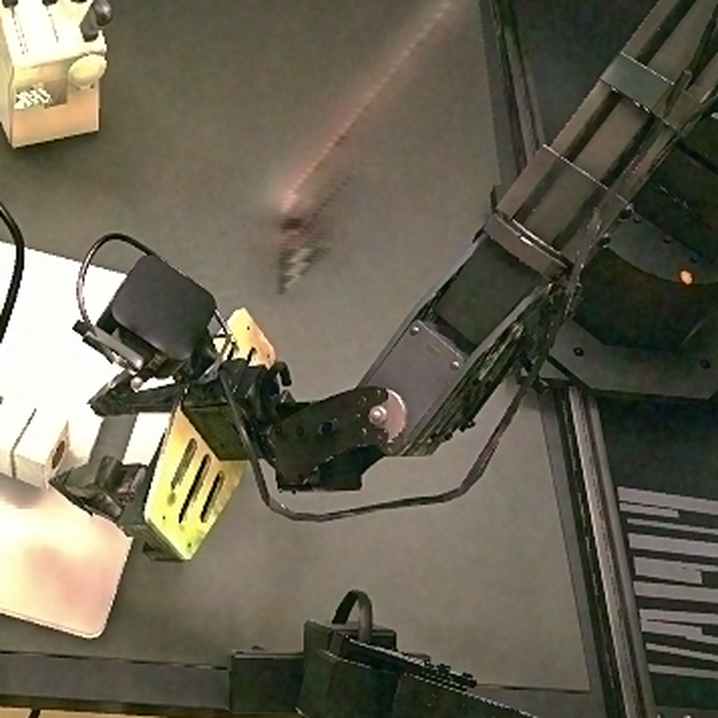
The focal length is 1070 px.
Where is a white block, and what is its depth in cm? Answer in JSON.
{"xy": [37, 457], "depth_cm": 66.6}
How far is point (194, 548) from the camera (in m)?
0.571
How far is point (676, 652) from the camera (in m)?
0.686
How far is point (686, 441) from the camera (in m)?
0.776
